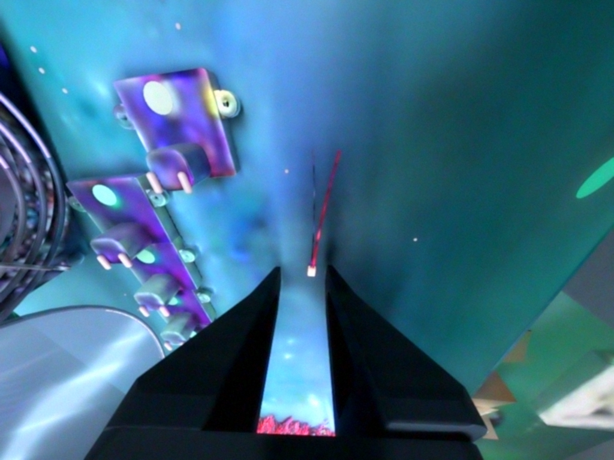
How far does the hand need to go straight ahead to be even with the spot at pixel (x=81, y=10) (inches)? 0.3 in
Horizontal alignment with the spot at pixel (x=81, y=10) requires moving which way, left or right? left
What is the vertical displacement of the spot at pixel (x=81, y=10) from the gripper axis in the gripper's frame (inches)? 4.4 in up
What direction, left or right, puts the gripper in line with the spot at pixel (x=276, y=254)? left
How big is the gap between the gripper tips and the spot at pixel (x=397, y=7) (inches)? 4.5 in
